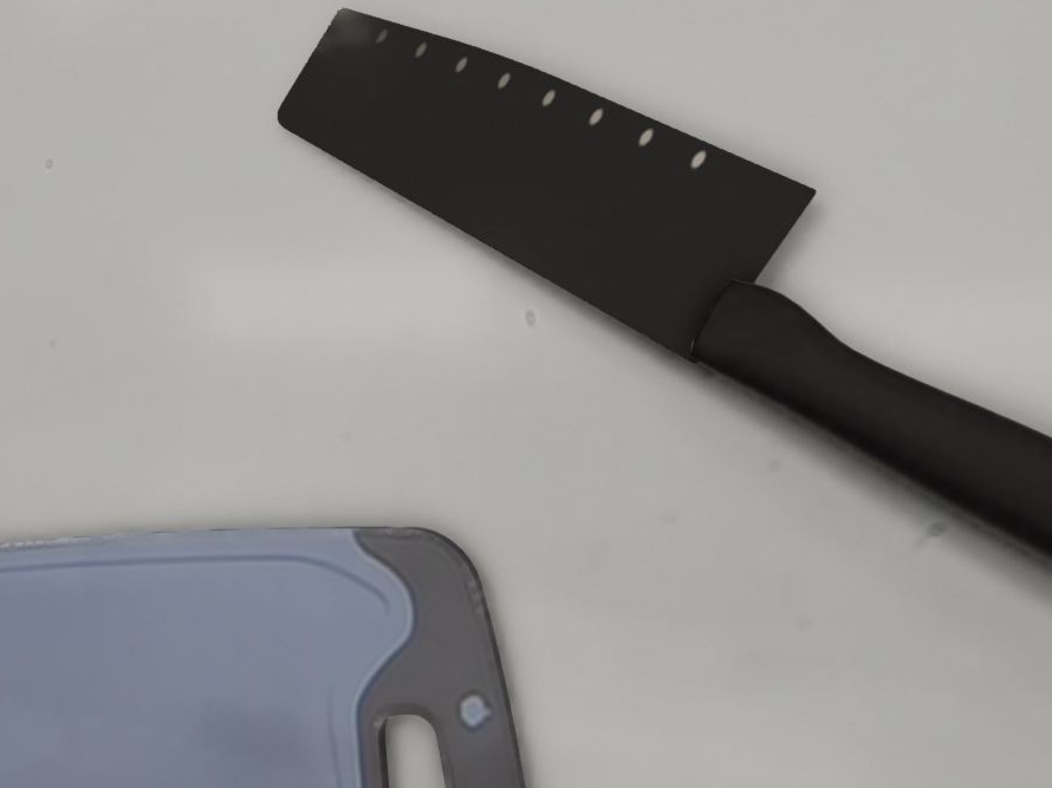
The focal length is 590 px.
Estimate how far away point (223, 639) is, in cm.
20.5
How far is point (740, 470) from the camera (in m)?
0.168
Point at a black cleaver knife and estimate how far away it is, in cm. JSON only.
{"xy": [430, 103], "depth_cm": 19.8}
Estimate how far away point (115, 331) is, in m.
0.235
